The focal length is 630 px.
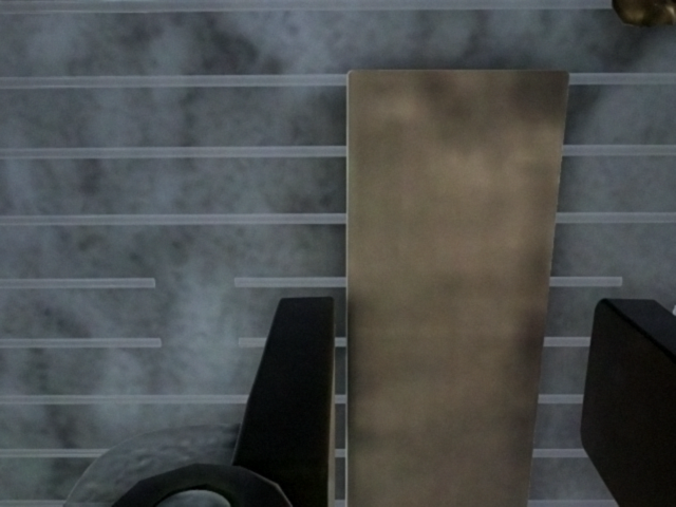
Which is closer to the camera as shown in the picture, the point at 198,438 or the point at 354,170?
the point at 198,438

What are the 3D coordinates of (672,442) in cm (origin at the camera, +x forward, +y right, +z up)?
(6.1, 3.2, -1.8)

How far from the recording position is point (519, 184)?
0.075 m

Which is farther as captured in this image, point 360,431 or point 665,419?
point 360,431

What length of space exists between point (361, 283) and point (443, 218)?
0.013m

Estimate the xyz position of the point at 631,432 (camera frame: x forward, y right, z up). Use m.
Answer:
(0.069, 0.032, -0.020)

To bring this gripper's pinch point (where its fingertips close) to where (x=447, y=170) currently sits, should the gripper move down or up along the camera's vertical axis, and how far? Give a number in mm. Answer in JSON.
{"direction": "up", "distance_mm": 25}

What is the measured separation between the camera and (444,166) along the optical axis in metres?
0.074

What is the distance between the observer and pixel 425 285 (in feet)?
0.257

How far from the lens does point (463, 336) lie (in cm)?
8.0

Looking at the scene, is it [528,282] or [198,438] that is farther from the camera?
[528,282]

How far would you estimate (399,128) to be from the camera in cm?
7.3

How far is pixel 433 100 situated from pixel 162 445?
4.6 centimetres

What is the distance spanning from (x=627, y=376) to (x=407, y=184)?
1.30 inches

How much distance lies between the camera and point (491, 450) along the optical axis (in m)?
0.085

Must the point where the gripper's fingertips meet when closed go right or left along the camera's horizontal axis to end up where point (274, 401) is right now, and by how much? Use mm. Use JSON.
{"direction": "left", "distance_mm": 21}

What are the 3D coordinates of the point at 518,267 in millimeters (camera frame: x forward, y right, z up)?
(78, 22, -2)

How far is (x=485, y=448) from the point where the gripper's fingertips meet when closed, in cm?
1.2

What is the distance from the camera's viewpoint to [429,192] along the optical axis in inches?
2.95

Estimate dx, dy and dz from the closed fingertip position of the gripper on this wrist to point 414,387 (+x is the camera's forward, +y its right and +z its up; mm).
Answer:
(-1, -6, -3)

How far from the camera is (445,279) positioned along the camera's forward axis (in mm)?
78

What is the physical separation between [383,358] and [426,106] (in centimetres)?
3.2

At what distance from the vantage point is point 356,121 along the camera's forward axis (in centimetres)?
7.3
